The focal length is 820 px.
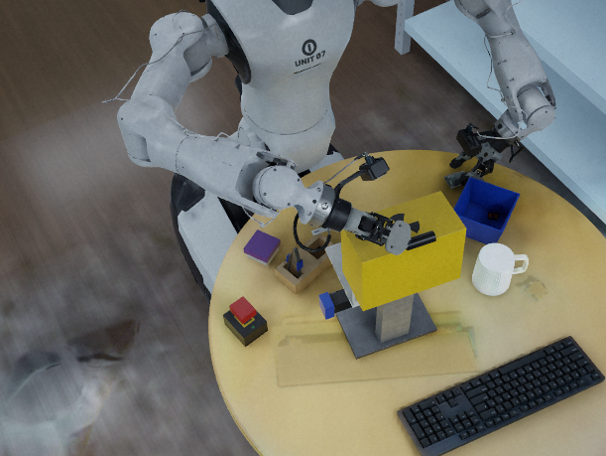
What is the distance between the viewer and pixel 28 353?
2.733m

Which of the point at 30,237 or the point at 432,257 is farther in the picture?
the point at 30,237

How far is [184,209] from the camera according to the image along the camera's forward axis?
2645 mm

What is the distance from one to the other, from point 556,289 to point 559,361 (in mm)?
205

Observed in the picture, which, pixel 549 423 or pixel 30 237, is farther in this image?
pixel 30 237

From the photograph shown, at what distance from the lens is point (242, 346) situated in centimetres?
187.8

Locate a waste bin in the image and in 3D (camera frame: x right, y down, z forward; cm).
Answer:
(494, 201), at (48.0, -6.7, 205.7)

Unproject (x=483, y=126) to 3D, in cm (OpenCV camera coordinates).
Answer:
(72.0, -40.4, 327.6)

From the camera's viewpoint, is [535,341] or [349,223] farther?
[535,341]

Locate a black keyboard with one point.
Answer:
(550, 368)

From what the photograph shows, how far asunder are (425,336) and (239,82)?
34.68 inches

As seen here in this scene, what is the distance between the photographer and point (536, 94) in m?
1.995

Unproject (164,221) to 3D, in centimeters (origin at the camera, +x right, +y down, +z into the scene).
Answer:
(-51.6, -2.6, 304.6)

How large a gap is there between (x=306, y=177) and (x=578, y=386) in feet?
2.810

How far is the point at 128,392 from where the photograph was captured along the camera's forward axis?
2634 mm

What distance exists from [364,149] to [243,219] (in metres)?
0.674

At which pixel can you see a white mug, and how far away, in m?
(498, 276), 1.872 m

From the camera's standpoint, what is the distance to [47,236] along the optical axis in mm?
3021

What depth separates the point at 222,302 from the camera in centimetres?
195.0

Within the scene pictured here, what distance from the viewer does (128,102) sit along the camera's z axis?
5.097ft
